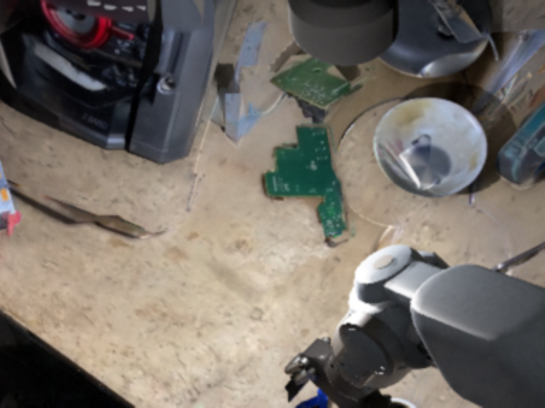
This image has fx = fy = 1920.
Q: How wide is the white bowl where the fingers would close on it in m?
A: 0.12 meters
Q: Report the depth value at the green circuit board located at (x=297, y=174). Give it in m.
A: 1.99 meters
